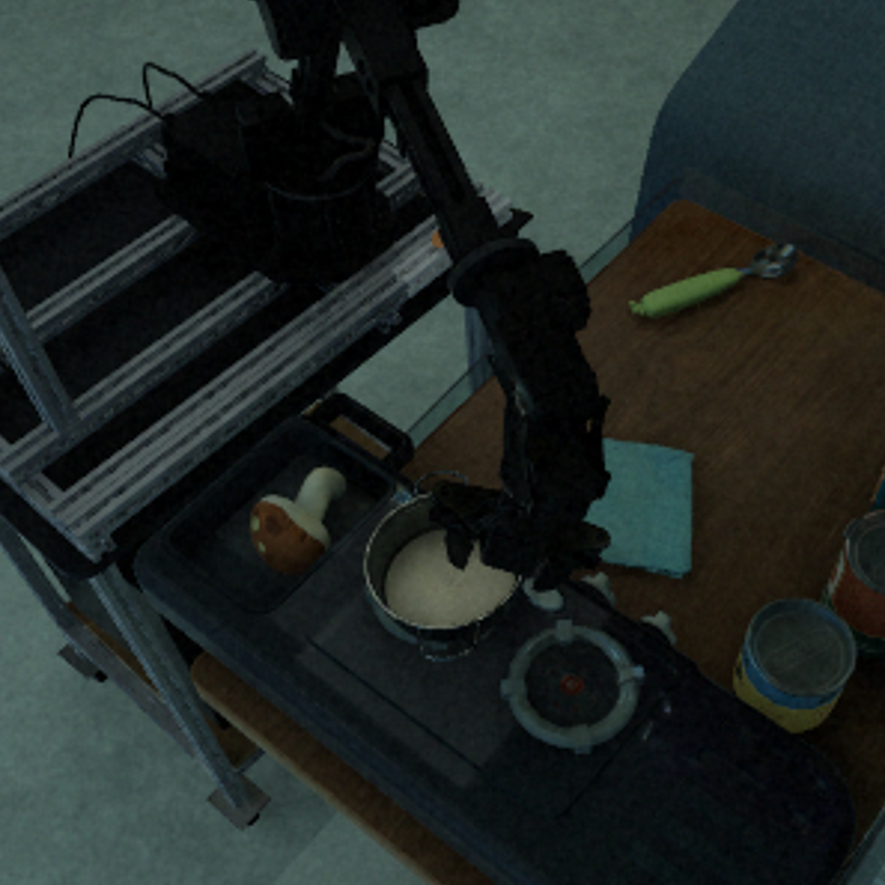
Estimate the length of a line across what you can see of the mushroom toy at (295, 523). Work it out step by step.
Physical size ≈ 7.9 cm
Opposite edges: (262, 557), (342, 477)
Apparent size = √((342 - 262)² + (557 - 477)²) = 113 px
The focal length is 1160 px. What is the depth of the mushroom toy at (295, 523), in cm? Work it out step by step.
Depth = focal length × physical size / apparent size = 1160 × 7.9 / 113 = 81.1 cm
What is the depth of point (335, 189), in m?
0.875
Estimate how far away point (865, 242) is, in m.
1.004
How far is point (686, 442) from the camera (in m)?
0.859
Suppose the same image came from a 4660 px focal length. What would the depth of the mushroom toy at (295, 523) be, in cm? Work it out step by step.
Depth = focal length × physical size / apparent size = 4660 × 7.9 / 113 = 325.8 cm
